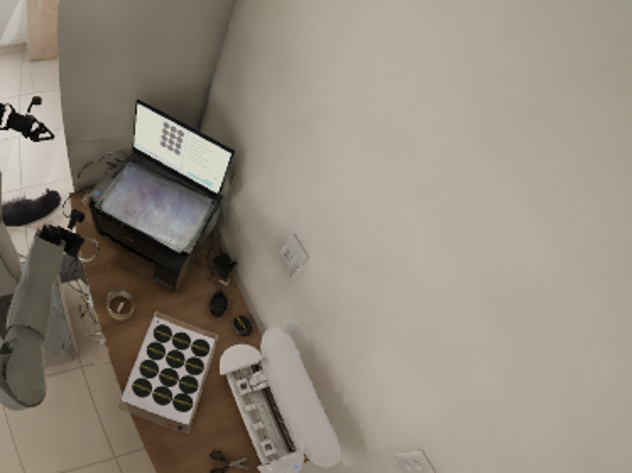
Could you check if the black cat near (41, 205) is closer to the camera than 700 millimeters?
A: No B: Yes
A: No
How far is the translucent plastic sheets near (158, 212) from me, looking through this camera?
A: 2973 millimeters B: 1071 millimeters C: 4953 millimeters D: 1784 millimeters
B: 1071 millimeters
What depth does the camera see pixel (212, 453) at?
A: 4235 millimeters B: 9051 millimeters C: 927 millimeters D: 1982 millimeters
C: 927 millimeters
